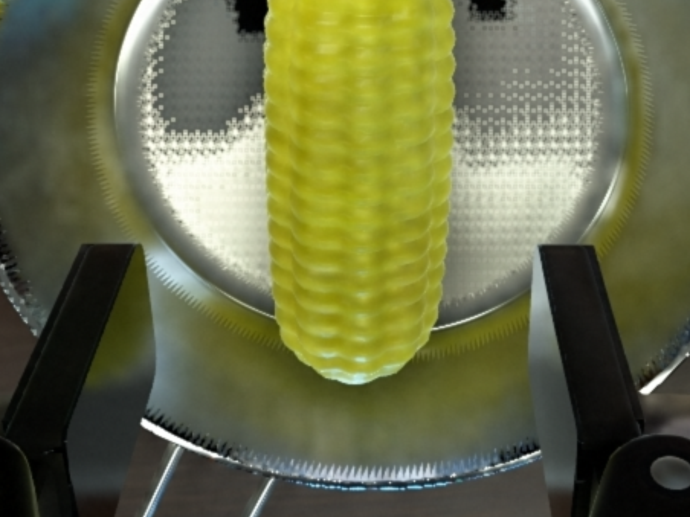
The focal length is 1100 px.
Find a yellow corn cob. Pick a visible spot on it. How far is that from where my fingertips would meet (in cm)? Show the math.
Where the fingertips would meet: pixel (340, 287), depth ≈ 14.9 cm
Yellow corn cob: pixel (344, 67), depth ≈ 16.6 cm
Ahead = object depth - fingertip depth = 16.6 - 14.9 = 1.7 cm
Right of the fingertips ≈ 0.0 cm
Down from the fingertips ≈ -3.1 cm
Straight-line distance = √(ahead² + right² + down²) = √(1.7² + 0.0² + (-3.1)²) = 3.5 cm
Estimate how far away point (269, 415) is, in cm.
21.9
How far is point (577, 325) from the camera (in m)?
0.124
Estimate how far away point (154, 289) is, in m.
0.216
